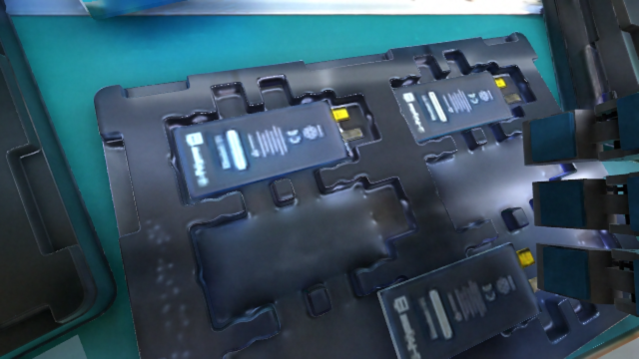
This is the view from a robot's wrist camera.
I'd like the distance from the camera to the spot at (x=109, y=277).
14.8 cm

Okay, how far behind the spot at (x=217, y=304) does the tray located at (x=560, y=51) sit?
13.8 cm

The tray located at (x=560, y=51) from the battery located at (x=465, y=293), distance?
27.4 cm

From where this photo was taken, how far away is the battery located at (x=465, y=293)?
16.5 cm

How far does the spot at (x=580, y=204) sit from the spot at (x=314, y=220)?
13.2 cm

